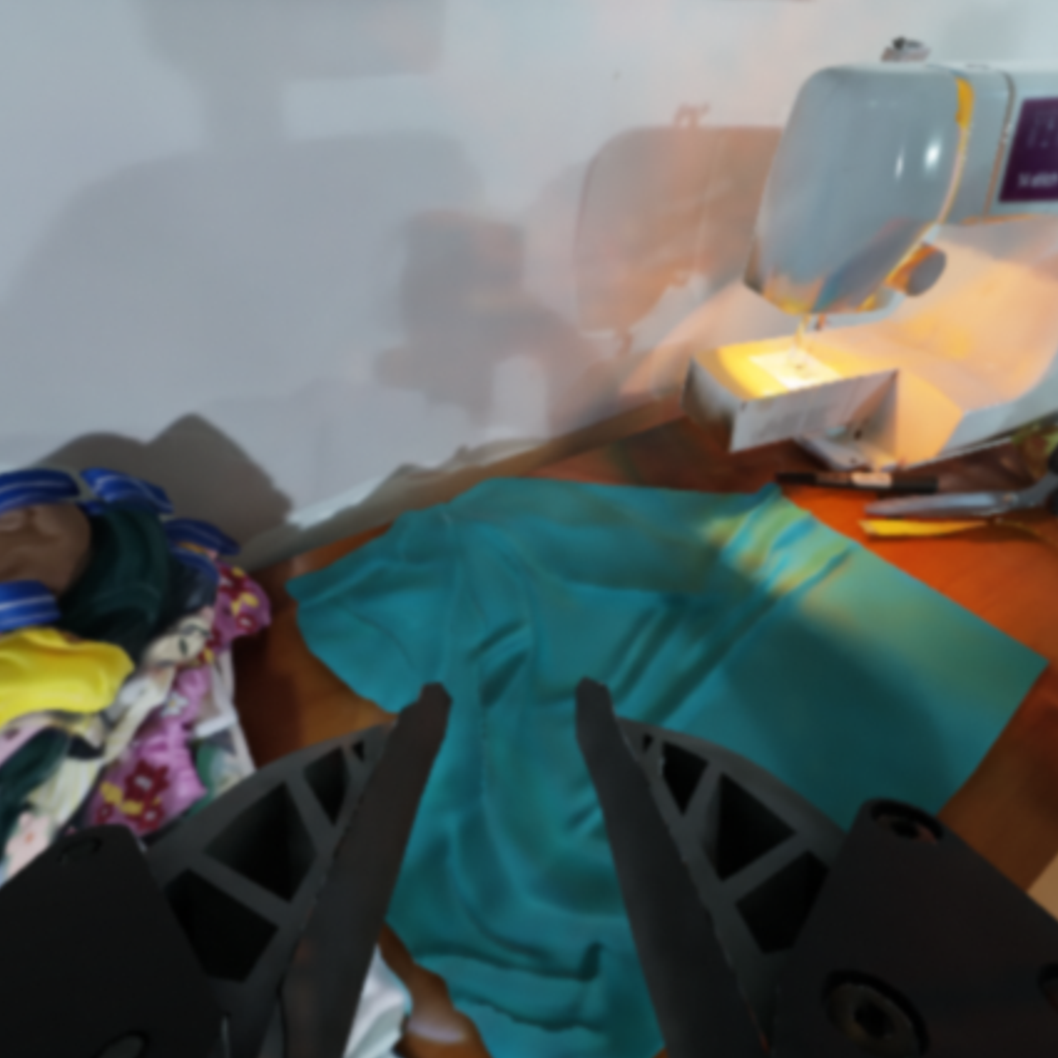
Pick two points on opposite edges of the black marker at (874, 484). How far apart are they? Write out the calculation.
Physical span ≈ 10.7 cm
Edge pixels: (814, 484), (938, 484)
Apparent span = 938 − 814 = 124 px
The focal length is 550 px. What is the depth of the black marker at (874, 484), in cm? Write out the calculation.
Distance from the camera = focal length × physical span / apparent span = 550 × 10.7 / 124 = 47.5 cm
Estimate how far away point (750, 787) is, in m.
0.07
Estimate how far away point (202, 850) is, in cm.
6.1
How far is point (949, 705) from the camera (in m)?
0.36
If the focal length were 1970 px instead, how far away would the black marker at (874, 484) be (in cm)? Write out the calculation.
Distance from the camera = focal length × physical span / apparent span = 1970 × 10.7 / 124 = 170.0 cm
